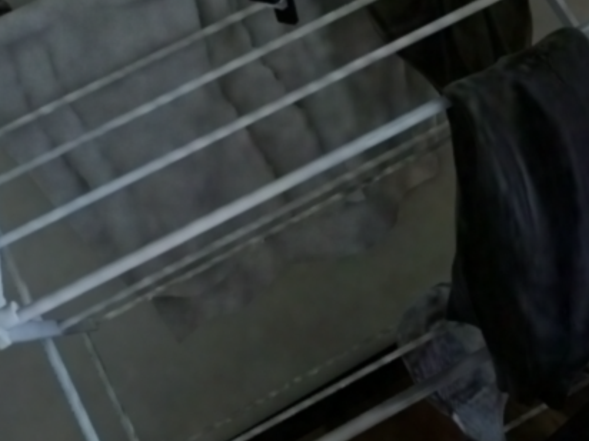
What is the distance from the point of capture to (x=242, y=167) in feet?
3.293

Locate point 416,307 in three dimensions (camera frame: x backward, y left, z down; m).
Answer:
(-1.074, -0.176, 0.125)

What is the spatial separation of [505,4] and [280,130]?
13.46 inches

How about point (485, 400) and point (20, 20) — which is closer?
point (20, 20)

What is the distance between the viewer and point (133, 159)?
0.938m

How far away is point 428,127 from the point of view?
1228 mm

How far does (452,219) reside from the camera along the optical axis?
1431 mm

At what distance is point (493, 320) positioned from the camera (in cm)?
75.1

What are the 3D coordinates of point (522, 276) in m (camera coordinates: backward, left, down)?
(-0.686, -0.208, 0.049)

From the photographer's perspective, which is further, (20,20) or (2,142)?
(2,142)

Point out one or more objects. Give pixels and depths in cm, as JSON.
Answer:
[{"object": "dark cloth", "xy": [512, 231], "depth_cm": 65.2}]

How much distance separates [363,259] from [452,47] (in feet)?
1.839

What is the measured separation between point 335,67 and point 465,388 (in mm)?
543

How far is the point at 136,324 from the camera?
3.979 ft

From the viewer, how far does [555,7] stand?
0.888 meters

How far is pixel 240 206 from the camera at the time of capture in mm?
559

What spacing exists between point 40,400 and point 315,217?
58.2 cm
